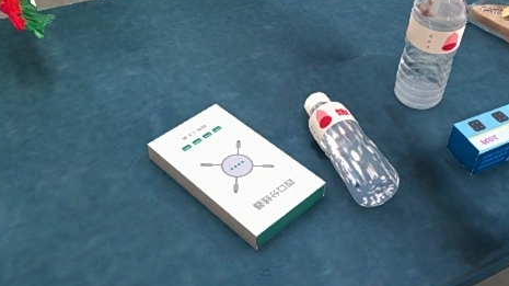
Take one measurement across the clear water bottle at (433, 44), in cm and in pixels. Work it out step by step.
Physical size ≈ 6.7 cm
Edges: (405, 37), (456, 51)
Apparent size = √((456 − 405)² + (51 − 37)²) = 53 px
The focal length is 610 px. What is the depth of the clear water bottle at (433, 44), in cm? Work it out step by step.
Depth = focal length × physical size / apparent size = 610 × 6.7 / 53 = 77.1 cm
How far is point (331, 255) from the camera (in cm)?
65.4
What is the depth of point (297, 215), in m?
0.688
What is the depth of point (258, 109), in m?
0.830
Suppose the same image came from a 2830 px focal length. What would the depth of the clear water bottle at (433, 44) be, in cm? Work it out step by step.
Depth = focal length × physical size / apparent size = 2830 × 6.7 / 53 = 357.8 cm
